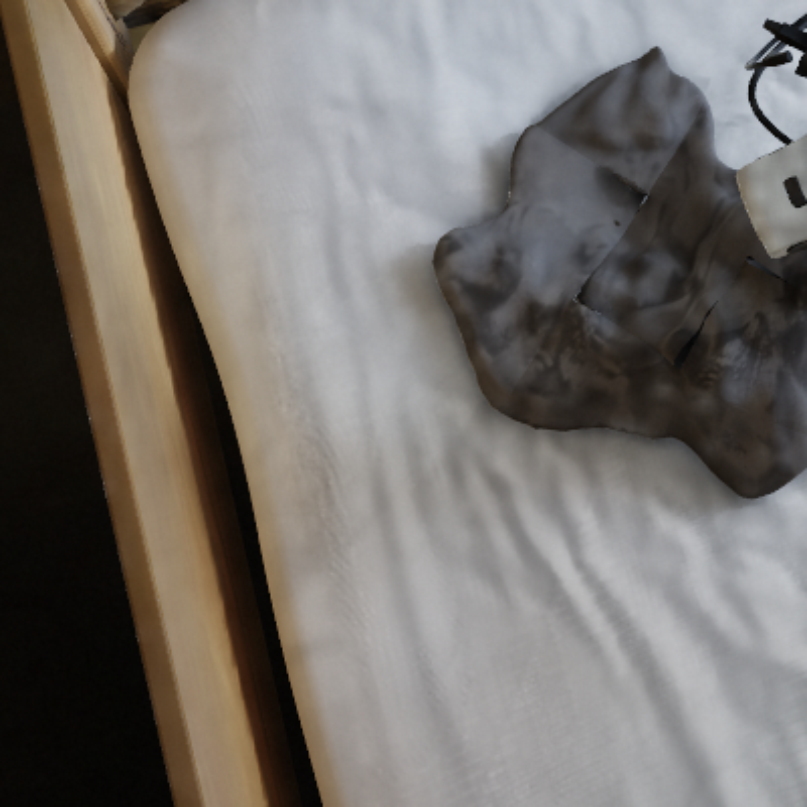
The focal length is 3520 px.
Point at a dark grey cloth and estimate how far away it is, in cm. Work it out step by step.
Pixel: (701, 309)
Opposite edges: (512, 155), (800, 473)
Apparent span = sqrt((800 - 512)^2 + (473 - 155)^2) = 429 px
True span ≈ 31.7 cm
Distance from the camera = focal length * true span / apparent span = 3520 * 31.7 / 429 = 260.1 cm
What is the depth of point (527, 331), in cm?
255.3
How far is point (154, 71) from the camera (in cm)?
263.3
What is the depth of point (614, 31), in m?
2.611
